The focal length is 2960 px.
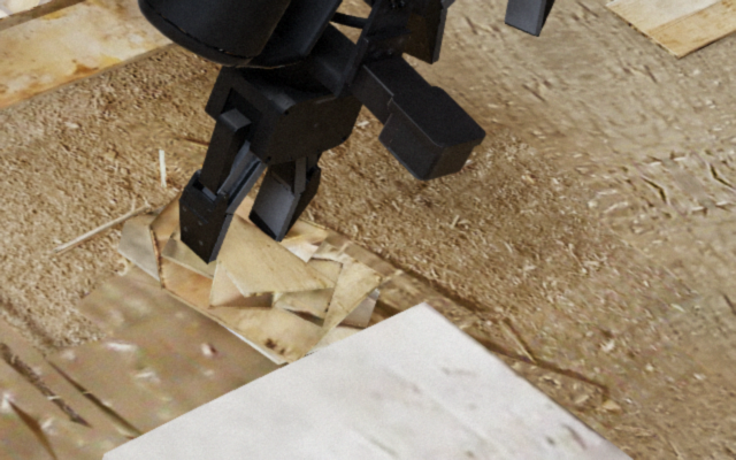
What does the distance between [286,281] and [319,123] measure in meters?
0.109

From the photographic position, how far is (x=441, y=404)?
1758mm

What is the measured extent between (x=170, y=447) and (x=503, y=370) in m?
0.261

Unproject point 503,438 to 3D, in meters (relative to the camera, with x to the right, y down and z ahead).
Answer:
(0.080, 0.124, 1.751)

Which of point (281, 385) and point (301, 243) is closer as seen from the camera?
point (281, 385)

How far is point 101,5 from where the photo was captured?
6.738ft

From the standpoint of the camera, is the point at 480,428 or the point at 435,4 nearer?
the point at 480,428

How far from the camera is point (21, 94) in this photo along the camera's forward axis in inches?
75.78

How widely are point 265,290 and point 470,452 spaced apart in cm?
17.7

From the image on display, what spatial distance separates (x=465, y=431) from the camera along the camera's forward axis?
1743mm

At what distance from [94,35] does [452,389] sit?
41.0 cm

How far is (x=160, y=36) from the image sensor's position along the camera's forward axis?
80.59 inches

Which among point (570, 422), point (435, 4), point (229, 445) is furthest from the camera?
point (435, 4)

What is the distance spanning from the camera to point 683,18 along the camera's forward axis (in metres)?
2.349

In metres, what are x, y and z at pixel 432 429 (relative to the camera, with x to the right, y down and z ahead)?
(0.038, 0.117, 1.734)

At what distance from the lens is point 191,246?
1825mm

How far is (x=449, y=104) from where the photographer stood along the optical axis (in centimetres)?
173.1
